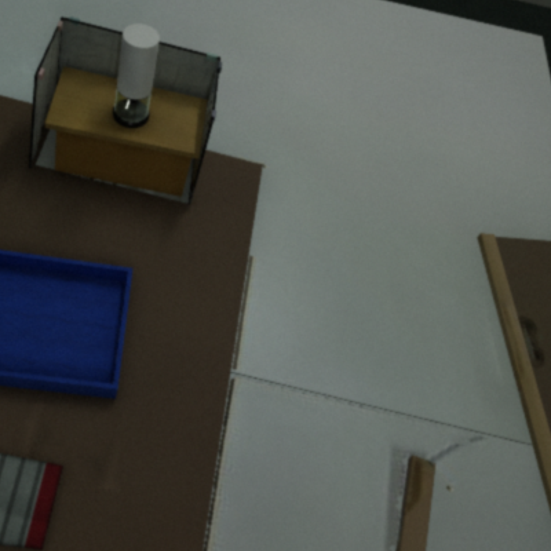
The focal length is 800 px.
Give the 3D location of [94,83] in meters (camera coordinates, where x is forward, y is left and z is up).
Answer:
(1.425, 0.328, 0.349)

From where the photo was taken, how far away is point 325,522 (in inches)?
49.81

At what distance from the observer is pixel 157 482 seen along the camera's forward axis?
122.7 cm

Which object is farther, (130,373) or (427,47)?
(427,47)

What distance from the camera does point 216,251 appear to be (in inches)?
57.74

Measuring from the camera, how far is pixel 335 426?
1.351 metres

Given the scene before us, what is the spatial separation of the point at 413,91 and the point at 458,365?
67.4 centimetres

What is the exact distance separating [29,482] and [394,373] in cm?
63.4

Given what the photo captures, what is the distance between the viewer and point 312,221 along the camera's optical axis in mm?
1559

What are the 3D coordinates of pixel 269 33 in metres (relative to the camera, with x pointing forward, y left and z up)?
(1.808, 0.013, 0.552)

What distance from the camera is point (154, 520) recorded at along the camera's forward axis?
119.9 cm

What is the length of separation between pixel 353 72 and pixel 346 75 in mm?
21

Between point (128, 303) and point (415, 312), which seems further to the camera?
point (415, 312)

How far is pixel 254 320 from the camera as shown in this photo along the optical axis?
1.415 meters

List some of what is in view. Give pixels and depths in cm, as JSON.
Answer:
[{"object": "grid-patterned enclosure", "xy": [178, 127], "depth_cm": 141.0}, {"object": "white cylinder", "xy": [138, 57], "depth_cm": 125.4}, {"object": "wooden box", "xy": [81, 161], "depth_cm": 143.9}]

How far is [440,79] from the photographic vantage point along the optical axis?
1866mm

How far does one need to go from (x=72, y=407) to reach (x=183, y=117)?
54.1 centimetres

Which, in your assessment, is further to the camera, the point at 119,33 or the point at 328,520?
the point at 119,33
